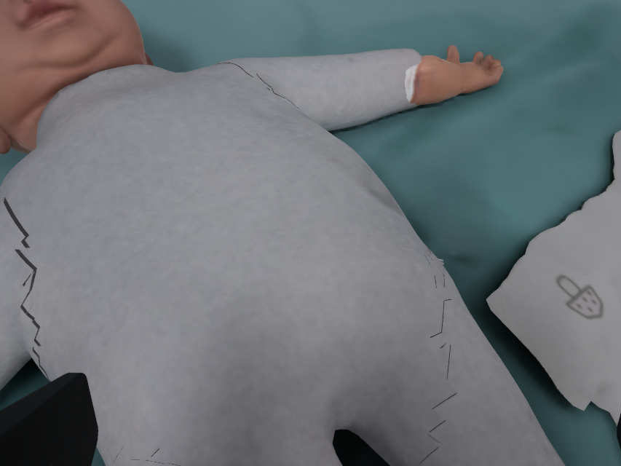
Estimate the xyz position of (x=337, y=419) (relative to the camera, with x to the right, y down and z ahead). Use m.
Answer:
(0.010, 0.069, 0.234)

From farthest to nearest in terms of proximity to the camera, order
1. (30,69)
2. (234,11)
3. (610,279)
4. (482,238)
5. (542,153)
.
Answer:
(234,11), (542,153), (482,238), (610,279), (30,69)

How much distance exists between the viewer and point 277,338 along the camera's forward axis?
222 mm

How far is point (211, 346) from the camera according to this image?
21.6cm

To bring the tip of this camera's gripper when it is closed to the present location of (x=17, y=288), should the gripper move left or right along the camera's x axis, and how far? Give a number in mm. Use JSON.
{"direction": "left", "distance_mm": 119}

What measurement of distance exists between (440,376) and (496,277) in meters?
0.12

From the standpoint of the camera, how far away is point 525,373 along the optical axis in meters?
0.30

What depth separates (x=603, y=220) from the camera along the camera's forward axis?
1.123ft

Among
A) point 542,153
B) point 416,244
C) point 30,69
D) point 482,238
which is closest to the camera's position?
point 416,244

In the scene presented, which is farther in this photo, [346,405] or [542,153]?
[542,153]

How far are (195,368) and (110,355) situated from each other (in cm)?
3.1

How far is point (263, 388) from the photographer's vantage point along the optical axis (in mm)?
216

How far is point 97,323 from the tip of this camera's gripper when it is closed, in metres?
0.14

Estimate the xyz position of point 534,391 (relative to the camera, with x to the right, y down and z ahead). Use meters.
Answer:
(0.107, 0.076, 0.299)

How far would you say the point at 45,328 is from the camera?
0.24 meters

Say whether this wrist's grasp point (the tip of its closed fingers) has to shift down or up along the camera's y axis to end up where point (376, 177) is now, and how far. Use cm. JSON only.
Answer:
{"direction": "up", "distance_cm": 5.3}

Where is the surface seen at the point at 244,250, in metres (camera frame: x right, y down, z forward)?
(-0.024, 0.007, 0.234)

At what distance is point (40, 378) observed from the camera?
0.30 m

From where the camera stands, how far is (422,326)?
0.755 ft

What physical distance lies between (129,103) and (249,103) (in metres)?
0.05

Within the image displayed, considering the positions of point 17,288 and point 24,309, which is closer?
point 17,288

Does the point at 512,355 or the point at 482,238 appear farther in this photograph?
the point at 482,238

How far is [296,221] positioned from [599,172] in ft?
0.75

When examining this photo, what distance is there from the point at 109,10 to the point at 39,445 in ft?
0.88

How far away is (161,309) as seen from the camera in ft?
0.73

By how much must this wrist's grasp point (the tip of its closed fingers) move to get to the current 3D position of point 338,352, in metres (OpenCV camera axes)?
(0.002, 0.014, 0.119)

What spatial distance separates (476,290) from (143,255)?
179 millimetres
